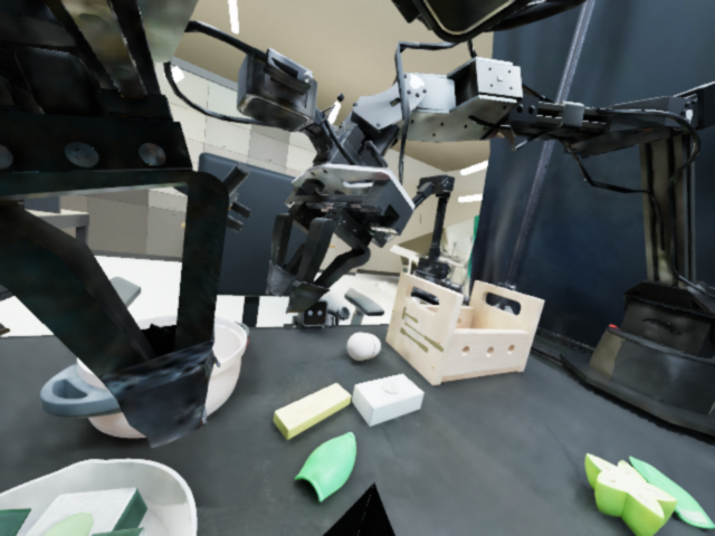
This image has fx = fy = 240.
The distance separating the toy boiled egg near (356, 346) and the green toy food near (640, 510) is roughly 0.266 m.
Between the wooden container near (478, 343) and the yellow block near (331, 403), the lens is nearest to the yellow block.
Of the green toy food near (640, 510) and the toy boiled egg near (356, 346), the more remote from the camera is the toy boiled egg.
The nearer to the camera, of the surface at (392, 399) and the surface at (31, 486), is the surface at (31, 486).
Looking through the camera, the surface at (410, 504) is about 0.168 m away.
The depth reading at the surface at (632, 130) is 0.255 m.
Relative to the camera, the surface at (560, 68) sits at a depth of 0.674 m.
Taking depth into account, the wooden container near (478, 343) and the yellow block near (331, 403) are 0.225 m apart.
